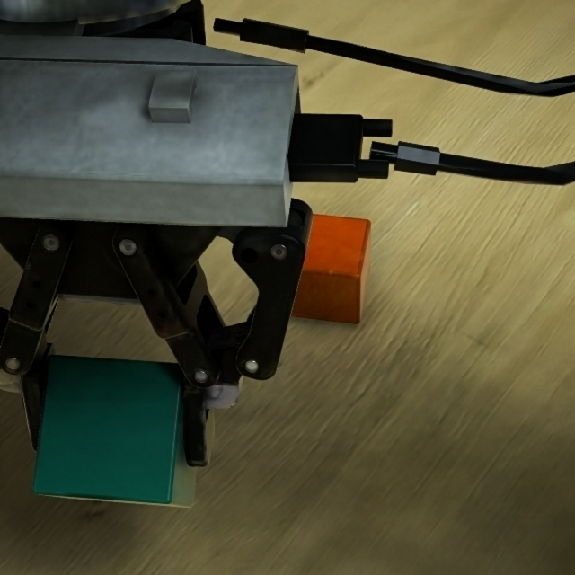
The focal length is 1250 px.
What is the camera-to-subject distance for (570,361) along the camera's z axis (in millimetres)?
621

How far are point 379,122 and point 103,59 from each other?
2.76 inches

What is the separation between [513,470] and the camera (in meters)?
0.583

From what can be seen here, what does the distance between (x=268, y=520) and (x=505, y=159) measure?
10.39 inches

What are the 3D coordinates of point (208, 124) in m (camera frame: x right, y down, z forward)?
(-0.019, -0.039, 0.295)

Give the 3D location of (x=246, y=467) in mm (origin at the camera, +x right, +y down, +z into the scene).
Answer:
(-19, 85, 591)

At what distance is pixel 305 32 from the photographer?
1.219ft

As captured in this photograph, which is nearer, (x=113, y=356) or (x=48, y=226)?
(x=48, y=226)

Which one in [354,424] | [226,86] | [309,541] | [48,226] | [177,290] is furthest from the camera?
[354,424]

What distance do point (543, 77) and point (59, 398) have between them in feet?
1.385

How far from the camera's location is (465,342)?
2.070ft

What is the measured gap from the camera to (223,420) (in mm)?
608

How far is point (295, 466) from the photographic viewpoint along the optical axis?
0.590 metres

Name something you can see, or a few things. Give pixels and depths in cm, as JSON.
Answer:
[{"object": "green block", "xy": [98, 417], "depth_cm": 44.3}]

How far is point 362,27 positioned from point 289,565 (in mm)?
375

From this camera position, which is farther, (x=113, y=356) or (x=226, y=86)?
(x=113, y=356)

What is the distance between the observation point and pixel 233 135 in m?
0.293

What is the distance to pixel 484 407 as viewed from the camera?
606mm
